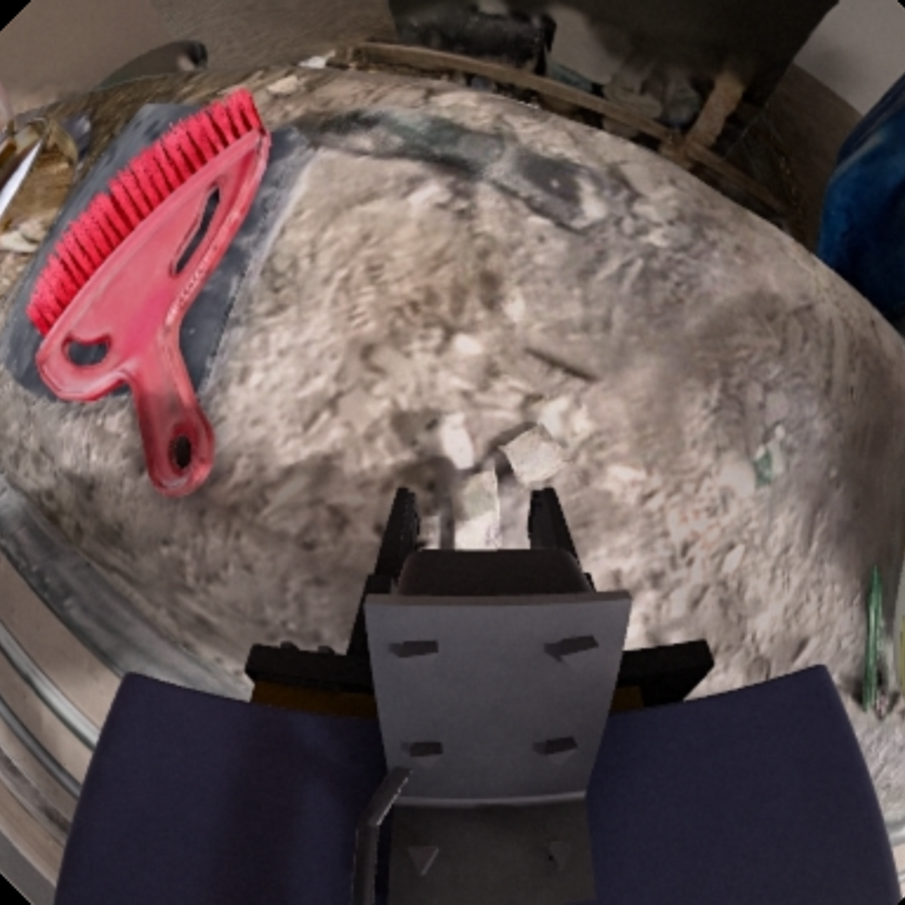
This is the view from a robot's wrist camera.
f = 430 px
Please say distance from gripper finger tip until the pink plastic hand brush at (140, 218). ~23.0 cm
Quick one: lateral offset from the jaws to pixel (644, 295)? right: 7.3 cm
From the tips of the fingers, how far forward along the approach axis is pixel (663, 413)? ~4.0 cm
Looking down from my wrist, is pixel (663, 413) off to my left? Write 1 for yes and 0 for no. 0
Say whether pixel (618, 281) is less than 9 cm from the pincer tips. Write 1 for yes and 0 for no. 0
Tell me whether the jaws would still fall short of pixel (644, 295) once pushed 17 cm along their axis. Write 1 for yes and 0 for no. 0
